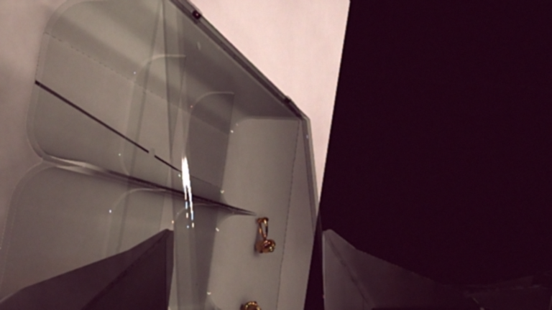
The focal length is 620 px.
the spot at pixel (300, 102) forward separation from the fingertips along the tool axis = 13 inches
the spot at pixel (0, 166) left/right of gripper = Left
the spot at pixel (33, 36) side relative to gripper (left/right) = Left
offset from gripper axis to the spot at pixel (300, 102) = 1 inch right; 2 inches up
